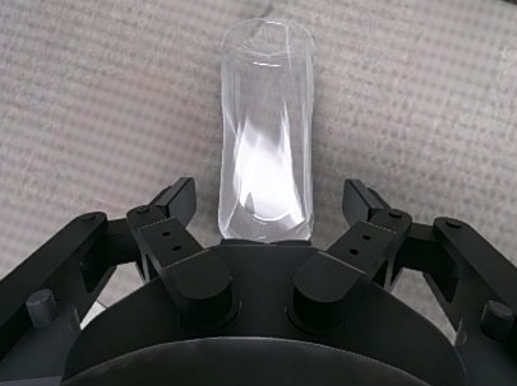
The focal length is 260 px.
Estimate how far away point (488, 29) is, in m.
0.20
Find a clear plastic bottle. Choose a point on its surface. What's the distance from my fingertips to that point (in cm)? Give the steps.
Where the fingertips would meet: at (269, 190), depth ≈ 15.4 cm
Clear plastic bottle: at (268, 181), depth ≈ 14.4 cm
Ahead = object depth - fingertip depth = 14.4 - 15.4 = -1.0 cm
Right of the fingertips ≈ 0.0 cm
Down from the fingertips ≈ -0.5 cm
Distance = √(ahead² + right² + down²) = √((-1.0)² + 0.0² + (-0.5)²) = 1.1 cm
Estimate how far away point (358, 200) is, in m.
0.12
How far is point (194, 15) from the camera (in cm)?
21.1
